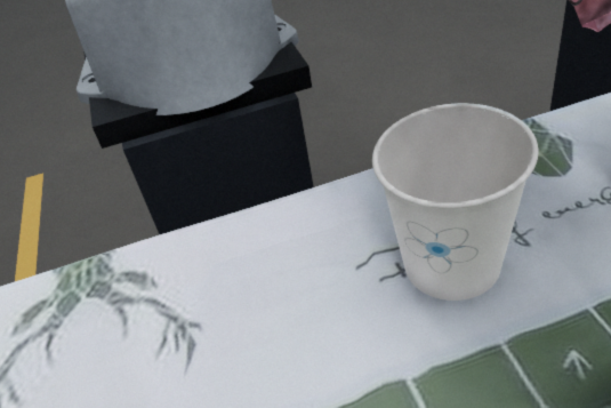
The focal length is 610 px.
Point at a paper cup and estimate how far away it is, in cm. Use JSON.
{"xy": [481, 178], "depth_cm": 32.4}
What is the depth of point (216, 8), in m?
0.43
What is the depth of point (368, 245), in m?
0.35
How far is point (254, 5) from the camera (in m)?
0.47
